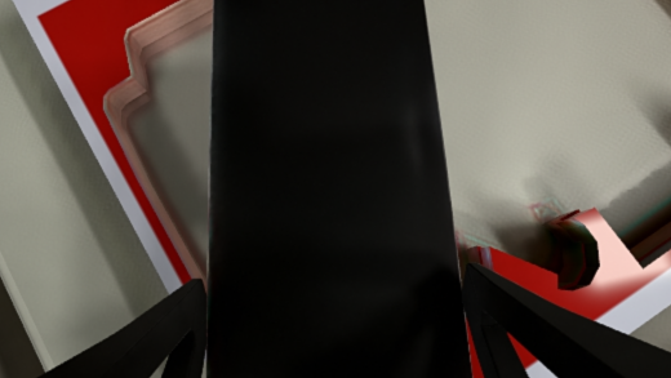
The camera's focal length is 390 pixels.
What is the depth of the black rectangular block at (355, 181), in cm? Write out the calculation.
Real size ≈ 7.8 cm
Endpoints: (207, 181), (449, 181)
Apparent size = 449 − 207 = 242 px
Distance = focal length × real size / apparent size = 390 × 7.8 / 242 = 12.6 cm
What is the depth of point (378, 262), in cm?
12.2
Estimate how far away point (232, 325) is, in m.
0.12
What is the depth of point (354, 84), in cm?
13.3
